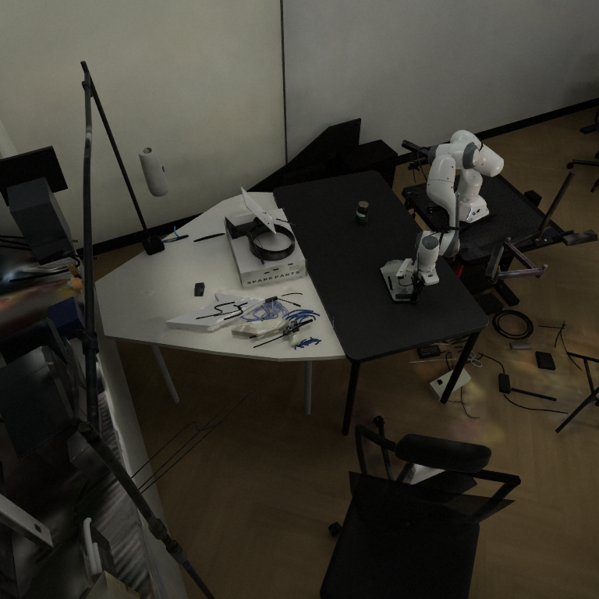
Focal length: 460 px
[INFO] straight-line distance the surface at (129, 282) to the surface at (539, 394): 2.3 metres.
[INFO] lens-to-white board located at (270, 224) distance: 2.2 metres.
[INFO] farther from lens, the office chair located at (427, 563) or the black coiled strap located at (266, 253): The black coiled strap.
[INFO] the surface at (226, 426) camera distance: 2.5 metres.
